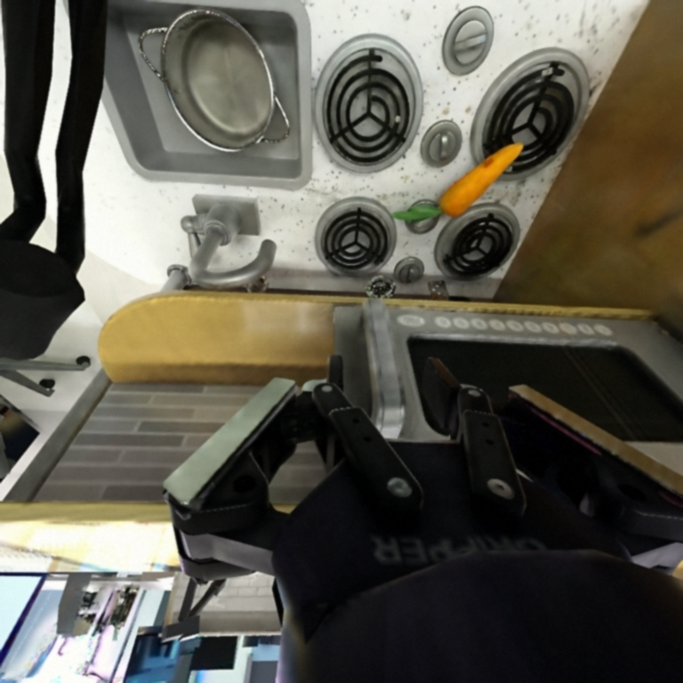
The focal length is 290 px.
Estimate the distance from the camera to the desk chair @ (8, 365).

The camera is separated from the desk chair @ (8, 365) by 132.6 centimeters.

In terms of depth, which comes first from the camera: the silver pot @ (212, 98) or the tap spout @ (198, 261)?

In this photo, of the silver pot @ (212, 98) and the tap spout @ (198, 261), the one closer to the camera is the tap spout.

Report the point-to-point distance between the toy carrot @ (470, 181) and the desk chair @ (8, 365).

The direct distance between the toy carrot @ (470, 181) and the desk chair @ (8, 365) works out to 196.9 centimeters.

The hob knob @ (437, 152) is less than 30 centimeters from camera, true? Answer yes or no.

No.

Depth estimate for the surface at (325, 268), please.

The distance from the camera to the surface at (325, 268) comes out to 51.6 centimeters.

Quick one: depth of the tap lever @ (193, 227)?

The range from the camera to the tap lever @ (193, 227) is 40.8 centimeters.

